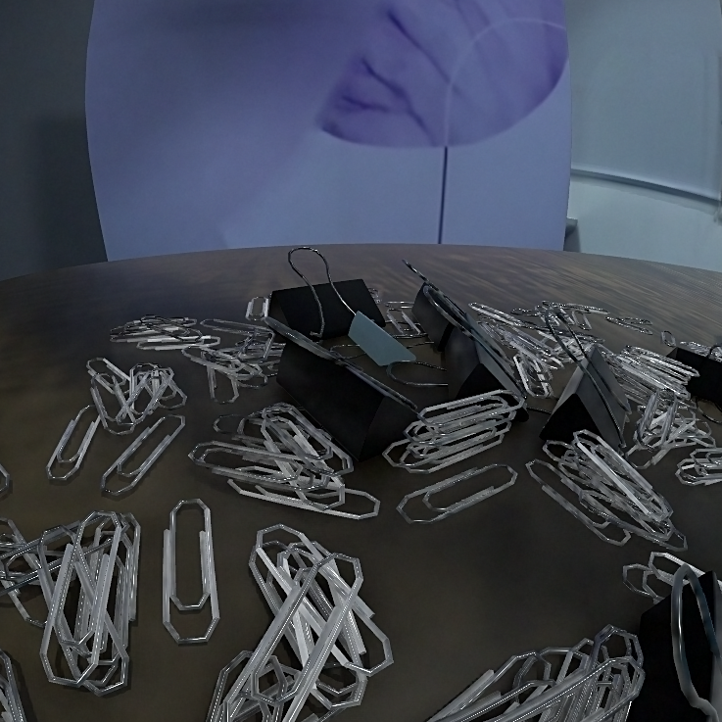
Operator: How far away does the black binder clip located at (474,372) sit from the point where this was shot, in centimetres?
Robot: 8.2
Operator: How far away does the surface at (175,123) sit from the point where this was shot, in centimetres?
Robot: 57.8
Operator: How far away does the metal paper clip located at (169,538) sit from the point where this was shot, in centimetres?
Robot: 4.9
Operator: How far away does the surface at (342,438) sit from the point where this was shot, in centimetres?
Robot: 7.3
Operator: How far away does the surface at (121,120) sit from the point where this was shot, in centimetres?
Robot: 53.4
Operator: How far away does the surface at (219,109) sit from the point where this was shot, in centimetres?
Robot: 58.7
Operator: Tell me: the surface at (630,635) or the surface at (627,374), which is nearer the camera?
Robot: surface at (630,635)
